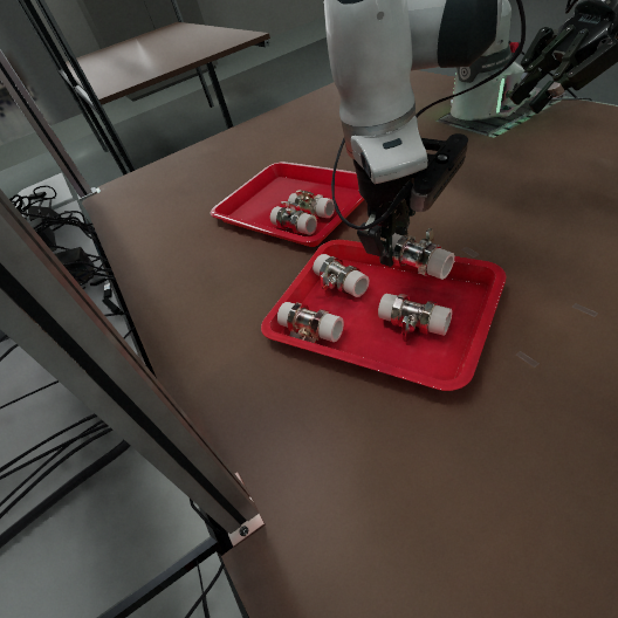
> Does the pipe fitting @ (293,220) fall at a range of less than 1.6m from the camera? Write 1 for yes and 0 for no.
1
> Does the spot at pixel (132,420) fall at a range of less than 0.6m from the camera? Write 1 for yes and 0 for no.
1
> Does the spot at pixel (458,273) fall at a range of less than 0.46m from the camera? Write 1 for yes and 0 for no.
0
> Does the spot at pixel (405,32) fall at a range of less than 0.19m from the camera? Write 1 for yes and 0 for no.
0
> Does the spot at pixel (443,396) fall at a range of less than 0.3m from the camera? Write 1 for yes and 0 for no.
0
> Does the spot at pixel (421,74) fall at a range of less than 1.1m from the camera? Write 1 for yes and 0 for no.
0
